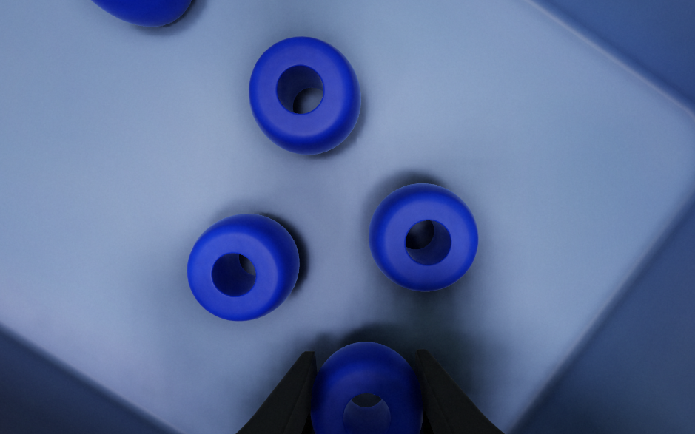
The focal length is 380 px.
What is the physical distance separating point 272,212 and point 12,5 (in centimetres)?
9.4

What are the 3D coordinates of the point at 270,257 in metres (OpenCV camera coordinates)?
(-0.019, 0.010, 0.093)

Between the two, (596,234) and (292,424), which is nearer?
(292,424)

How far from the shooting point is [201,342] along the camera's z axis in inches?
4.65

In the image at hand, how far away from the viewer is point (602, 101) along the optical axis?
0.352ft

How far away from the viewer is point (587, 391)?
0.342ft

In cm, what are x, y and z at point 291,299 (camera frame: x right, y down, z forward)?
(-1.7, 2.5, 11.6)

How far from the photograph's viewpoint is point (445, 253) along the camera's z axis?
9.3cm

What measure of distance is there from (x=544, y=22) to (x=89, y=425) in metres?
0.172

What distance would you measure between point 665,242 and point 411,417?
0.293 feet

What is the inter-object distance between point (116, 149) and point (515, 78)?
11.8 cm

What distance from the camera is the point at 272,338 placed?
0.117m

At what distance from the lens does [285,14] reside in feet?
0.355

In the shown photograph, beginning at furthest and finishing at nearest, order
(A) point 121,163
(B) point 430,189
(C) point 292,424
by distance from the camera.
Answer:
(A) point 121,163
(B) point 430,189
(C) point 292,424

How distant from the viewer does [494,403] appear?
11.7cm

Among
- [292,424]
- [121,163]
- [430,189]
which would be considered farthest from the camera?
[121,163]

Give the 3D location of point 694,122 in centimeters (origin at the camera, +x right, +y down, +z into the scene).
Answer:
(9.8, -2.7, 10.7)

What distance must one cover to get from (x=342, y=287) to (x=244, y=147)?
0.051 meters

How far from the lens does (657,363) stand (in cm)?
9.3

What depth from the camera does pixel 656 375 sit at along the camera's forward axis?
3.61 inches

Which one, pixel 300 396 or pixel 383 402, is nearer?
pixel 300 396

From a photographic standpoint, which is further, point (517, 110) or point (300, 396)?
point (517, 110)
